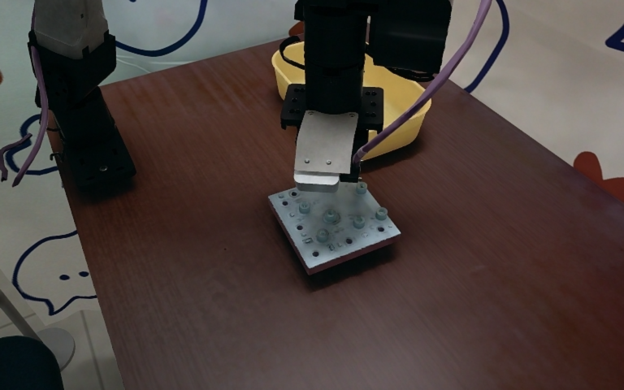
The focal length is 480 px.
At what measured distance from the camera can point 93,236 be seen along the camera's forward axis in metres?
0.553

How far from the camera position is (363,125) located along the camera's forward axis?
46.8 centimetres

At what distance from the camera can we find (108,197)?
1.957 feet

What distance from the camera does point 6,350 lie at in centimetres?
74.0

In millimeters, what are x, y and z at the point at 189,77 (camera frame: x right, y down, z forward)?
(-201, -193, 791)

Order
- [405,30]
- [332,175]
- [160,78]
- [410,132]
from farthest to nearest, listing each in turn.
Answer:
[160,78]
[410,132]
[332,175]
[405,30]

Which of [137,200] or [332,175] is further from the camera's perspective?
[137,200]

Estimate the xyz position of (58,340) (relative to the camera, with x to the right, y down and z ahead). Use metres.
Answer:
(-0.654, 0.377, 1.244)

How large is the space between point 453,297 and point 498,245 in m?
0.095

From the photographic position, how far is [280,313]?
486 millimetres

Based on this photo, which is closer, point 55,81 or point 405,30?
point 405,30

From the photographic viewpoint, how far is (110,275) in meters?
0.515

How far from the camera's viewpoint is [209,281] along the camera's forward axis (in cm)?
51.1

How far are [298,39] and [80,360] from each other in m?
1.117

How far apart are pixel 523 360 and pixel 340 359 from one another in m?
0.172

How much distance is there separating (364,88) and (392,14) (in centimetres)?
12.2

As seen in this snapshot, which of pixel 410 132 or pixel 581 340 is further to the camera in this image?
pixel 410 132

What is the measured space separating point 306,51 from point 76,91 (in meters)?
0.279

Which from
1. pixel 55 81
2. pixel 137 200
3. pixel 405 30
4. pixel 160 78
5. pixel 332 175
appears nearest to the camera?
pixel 405 30

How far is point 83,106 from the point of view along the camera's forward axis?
1.899ft

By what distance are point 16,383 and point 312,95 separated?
61.9 cm

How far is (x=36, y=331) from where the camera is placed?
1.275 m

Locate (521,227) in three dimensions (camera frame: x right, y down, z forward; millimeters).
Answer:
(247, 39, 569)
